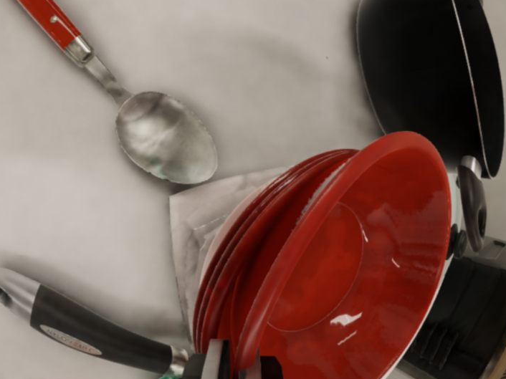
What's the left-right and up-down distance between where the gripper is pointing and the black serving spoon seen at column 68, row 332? 0.090m to the left; 0.017m down
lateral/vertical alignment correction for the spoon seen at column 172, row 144 0.037m to the left; 0.077m up
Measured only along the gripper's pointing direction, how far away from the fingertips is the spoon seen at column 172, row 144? 0.067m
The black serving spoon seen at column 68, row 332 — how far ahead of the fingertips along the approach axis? 0.014m
